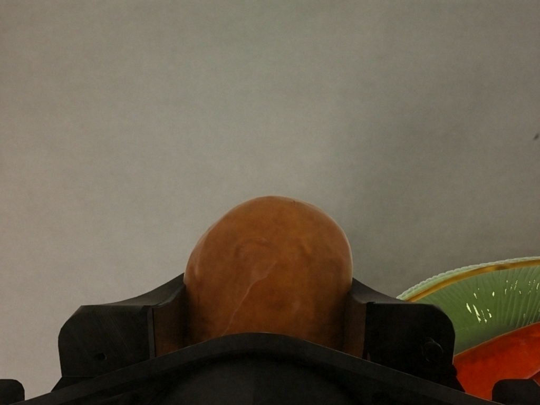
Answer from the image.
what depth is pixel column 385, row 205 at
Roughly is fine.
26 centimeters
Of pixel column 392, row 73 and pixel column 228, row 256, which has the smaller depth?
Pixel column 228, row 256
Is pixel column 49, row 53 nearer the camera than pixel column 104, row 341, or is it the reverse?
Pixel column 104, row 341
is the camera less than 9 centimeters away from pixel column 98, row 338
Nope
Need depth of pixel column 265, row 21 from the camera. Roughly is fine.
22 centimeters
